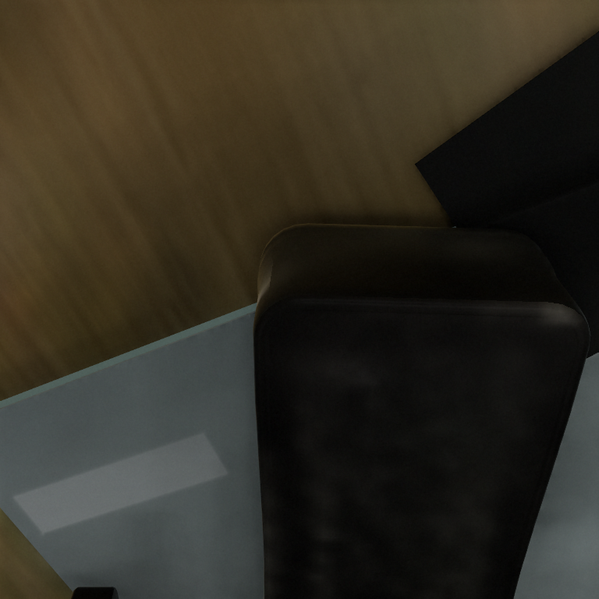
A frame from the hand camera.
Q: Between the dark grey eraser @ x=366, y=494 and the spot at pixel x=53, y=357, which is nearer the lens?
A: dark grey eraser @ x=366, y=494
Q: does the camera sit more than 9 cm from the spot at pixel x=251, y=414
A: yes
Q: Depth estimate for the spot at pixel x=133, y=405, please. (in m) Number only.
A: 0.14
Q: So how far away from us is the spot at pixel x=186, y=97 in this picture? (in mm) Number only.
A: 114
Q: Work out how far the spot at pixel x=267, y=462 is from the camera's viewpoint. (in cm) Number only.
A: 11
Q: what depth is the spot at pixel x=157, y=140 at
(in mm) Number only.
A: 118
